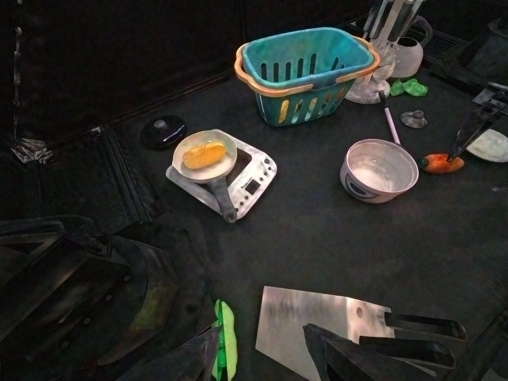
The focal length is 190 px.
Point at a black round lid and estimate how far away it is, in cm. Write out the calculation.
Position in the image: (164, 134)
Opposite edges: (140, 140), (186, 124)
Apparent span = √((186 − 140)² + (140 − 124)²) = 49 px
Actual span ≈ 11.3 cm
Distance = focal length × actual span ÷ apparent span = 190 × 11.3 ÷ 49 = 43.8 cm
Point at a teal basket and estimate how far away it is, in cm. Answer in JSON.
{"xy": [269, 49], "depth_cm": 43.6}
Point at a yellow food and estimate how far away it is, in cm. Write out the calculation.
Position in the image: (199, 161)
Opposite edges: (183, 161), (226, 150)
Apparent span = √((226 − 183)² + (161 − 150)²) = 44 px
Actual span ≈ 8.0 cm
Distance = focal length × actual span ÷ apparent span = 190 × 8.0 ÷ 44 = 34.5 cm
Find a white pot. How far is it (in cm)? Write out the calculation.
Position in the image: (389, 165)
Opposite edges: (361, 140), (392, 198)
Apparent span = √((392 − 361)² + (198 − 140)²) = 66 px
Actual span ≈ 11.8 cm
Distance = focal length × actual span ÷ apparent span = 190 × 11.8 ÷ 66 = 34.0 cm
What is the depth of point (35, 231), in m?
0.138
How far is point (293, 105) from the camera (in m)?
0.397
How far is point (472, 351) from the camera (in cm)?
24.6
